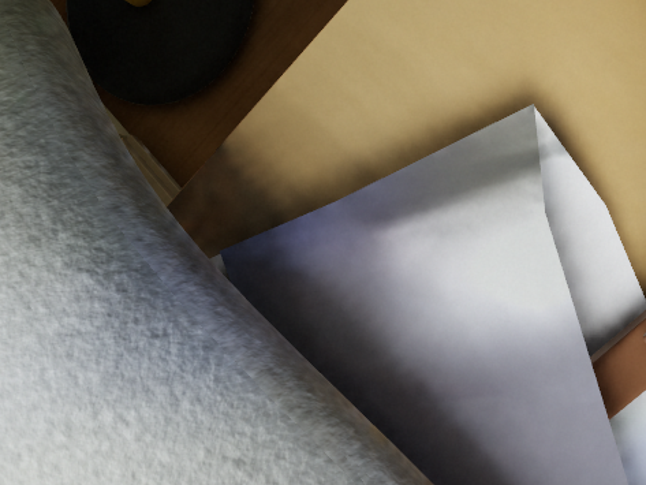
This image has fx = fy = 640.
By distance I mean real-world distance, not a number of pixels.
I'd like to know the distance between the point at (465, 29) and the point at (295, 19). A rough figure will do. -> 0.86 meters.
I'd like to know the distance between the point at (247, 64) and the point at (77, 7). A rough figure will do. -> 0.32 meters.
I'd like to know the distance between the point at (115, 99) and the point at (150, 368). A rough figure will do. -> 1.05 meters.
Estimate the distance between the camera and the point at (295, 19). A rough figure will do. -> 1.01 meters.
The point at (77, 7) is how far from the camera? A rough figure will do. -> 1.09 meters.
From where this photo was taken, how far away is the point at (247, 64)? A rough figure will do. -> 1.04 meters.
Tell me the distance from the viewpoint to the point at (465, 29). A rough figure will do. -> 0.20 meters.
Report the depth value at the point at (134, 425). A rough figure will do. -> 0.14 meters.
